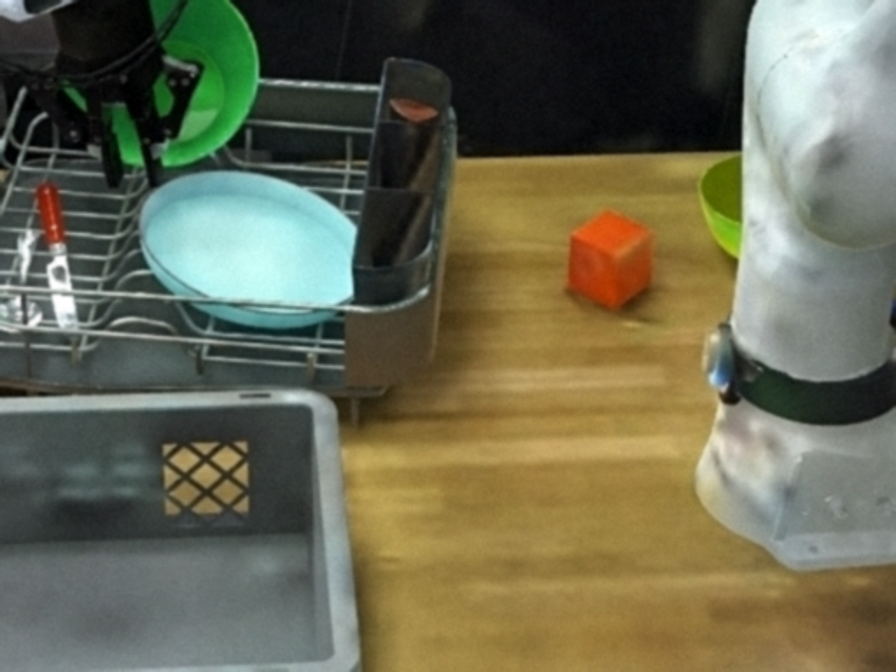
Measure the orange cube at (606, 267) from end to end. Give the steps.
Real span: about 6.9 cm
Edge pixels: (592, 298), (628, 220)
Span in the image = sqrt((628 - 592)^2 + (298 - 220)^2) = 86 px
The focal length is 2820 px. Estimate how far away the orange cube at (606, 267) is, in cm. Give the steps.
Depth = focal length * real span / span in the image = 2820 * 6.9 / 86 = 226.3 cm
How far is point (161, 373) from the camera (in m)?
2.146
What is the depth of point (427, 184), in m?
2.244
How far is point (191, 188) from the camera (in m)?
2.238
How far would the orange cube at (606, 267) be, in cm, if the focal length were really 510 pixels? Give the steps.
Depth = focal length * real span / span in the image = 510 * 6.9 / 86 = 40.9 cm
